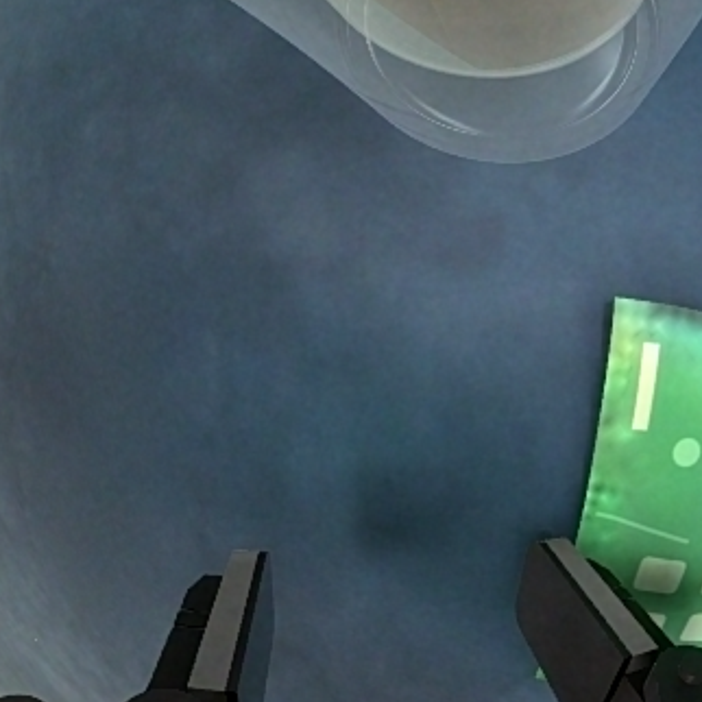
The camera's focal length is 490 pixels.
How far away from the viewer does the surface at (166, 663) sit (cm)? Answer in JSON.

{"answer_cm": 5.7}

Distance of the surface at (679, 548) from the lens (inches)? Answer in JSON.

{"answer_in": 3.0}

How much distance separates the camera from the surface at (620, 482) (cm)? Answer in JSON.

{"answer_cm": 8.2}

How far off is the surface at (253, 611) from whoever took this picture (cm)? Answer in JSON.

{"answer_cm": 6.6}

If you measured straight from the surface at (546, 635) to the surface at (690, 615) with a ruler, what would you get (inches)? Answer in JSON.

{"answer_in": 1.5}

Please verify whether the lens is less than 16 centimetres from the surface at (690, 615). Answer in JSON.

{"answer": true}

